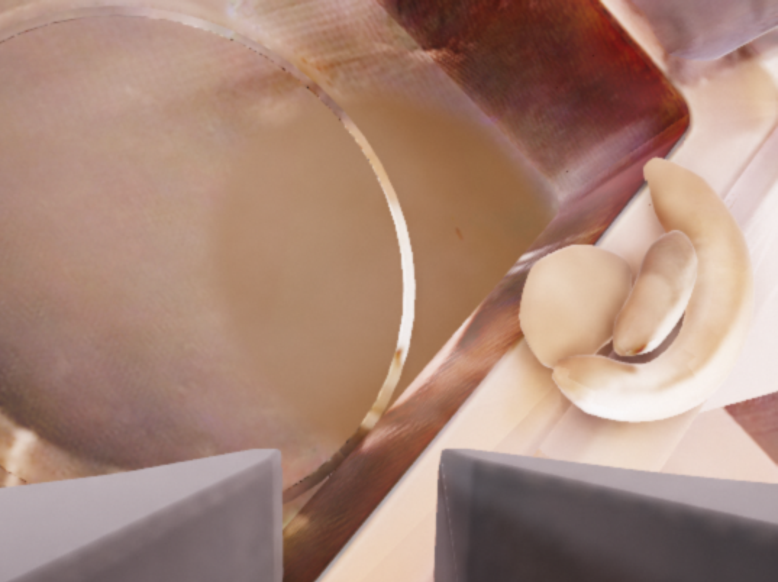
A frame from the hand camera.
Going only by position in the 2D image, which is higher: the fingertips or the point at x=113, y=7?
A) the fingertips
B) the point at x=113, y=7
B

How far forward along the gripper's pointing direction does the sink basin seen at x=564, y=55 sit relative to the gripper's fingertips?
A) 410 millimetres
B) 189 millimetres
A

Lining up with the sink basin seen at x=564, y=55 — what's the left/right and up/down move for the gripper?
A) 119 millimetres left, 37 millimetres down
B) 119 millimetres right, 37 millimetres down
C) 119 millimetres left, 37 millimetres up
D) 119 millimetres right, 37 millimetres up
D

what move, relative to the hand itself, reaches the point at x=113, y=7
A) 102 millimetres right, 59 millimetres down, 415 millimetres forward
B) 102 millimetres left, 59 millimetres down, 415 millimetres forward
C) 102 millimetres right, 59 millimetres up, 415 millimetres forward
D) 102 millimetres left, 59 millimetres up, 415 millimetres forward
D

